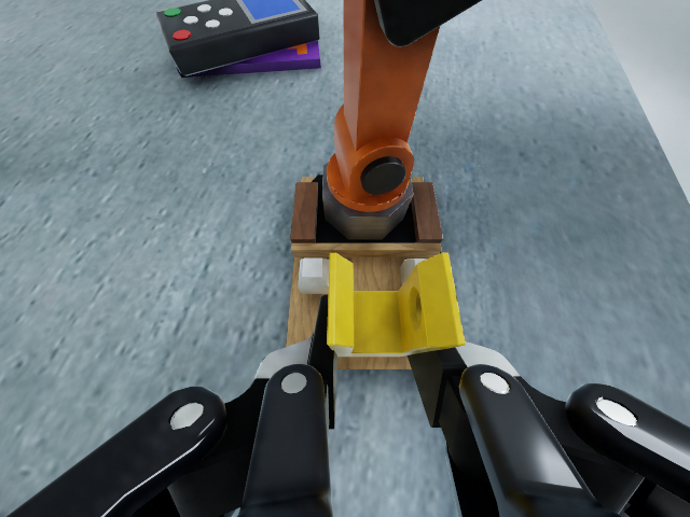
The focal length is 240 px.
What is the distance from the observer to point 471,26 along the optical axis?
22.7 cm

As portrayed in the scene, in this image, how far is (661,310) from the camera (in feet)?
0.390

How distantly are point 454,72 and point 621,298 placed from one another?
0.194 metres

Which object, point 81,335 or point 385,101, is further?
point 81,335

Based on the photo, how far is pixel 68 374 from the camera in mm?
108

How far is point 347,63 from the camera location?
6.9 cm

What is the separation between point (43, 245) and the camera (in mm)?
135

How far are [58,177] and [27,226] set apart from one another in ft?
0.120

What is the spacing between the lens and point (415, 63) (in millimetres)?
60

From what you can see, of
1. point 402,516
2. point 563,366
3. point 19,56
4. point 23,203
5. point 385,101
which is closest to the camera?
point 385,101

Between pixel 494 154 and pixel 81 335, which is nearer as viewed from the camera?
pixel 81 335

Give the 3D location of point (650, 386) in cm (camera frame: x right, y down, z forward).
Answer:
(13.2, 5.5, 10.5)

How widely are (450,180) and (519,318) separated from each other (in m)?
0.087

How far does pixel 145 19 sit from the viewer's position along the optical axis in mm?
234

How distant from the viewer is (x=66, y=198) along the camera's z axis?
0.484ft

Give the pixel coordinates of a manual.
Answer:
(294, 59)

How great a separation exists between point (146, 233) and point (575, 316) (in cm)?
22.8

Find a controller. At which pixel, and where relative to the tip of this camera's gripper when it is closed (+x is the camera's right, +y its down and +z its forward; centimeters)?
[294,23], offset (-4.8, -20.0, 9.0)

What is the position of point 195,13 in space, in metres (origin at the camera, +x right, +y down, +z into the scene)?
(-0.113, -0.186, 0.186)
